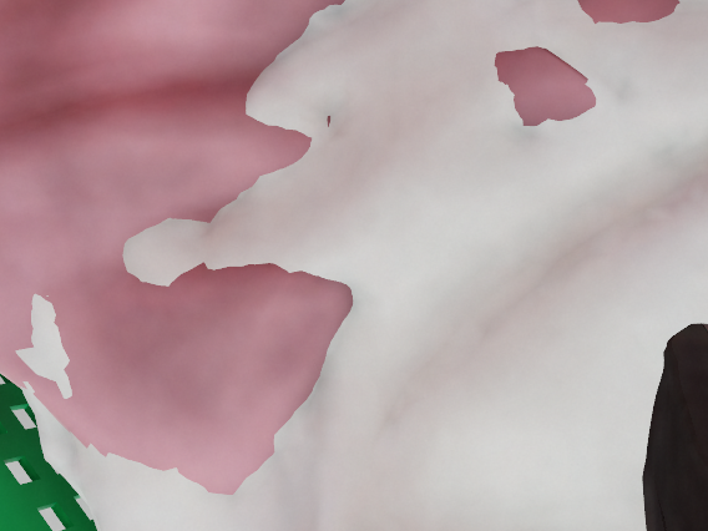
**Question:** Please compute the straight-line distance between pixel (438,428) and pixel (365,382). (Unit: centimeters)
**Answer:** Best guess: 1.5 centimeters.

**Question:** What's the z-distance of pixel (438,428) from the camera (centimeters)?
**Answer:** Roughly 24.1 centimeters.

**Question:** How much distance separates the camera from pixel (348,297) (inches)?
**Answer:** It's roughly 10.0 inches from the lens.

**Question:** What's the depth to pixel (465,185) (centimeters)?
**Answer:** Looks like 24.7 centimeters.

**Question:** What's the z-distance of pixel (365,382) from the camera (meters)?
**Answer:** It's roughly 0.252 meters from the lens.

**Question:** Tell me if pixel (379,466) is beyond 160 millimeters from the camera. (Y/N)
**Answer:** Y

